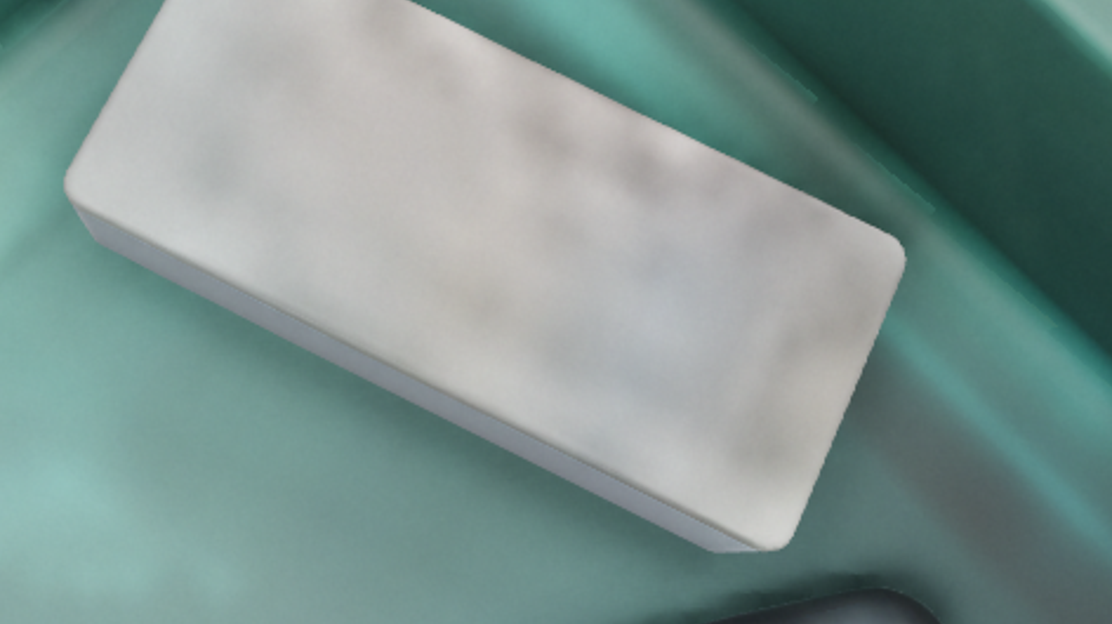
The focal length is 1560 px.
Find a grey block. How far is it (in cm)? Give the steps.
Position in the image: (279, 147)
Edge pixels: (127, 64), (843, 413)
Size in pixels = sqrt((843 - 127)**2 + (413 - 64)**2) = 797 px
Physical size ~ 12.2 cm
Distance = focal length * physical size / size in pixels = 1560 * 12.2 / 797 = 23.9 cm
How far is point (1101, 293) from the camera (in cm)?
25.4
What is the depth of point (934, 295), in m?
0.275
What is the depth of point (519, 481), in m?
0.263
